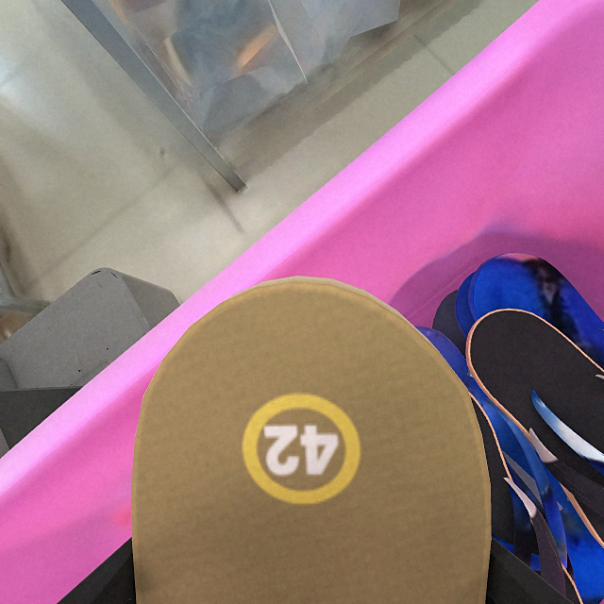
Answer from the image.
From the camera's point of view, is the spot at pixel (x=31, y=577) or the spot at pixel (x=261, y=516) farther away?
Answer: spot at pixel (x=31, y=577)
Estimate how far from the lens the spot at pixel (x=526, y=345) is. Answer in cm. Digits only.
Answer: 35.7
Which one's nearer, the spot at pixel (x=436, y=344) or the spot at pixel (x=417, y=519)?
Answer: spot at pixel (x=417, y=519)
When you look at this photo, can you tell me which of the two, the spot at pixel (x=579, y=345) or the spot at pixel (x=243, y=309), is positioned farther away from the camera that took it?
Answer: spot at pixel (x=579, y=345)
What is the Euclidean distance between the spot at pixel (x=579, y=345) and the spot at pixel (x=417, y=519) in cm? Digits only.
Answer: 34.4
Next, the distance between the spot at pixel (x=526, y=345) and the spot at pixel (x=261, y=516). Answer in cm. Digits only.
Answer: 32.6
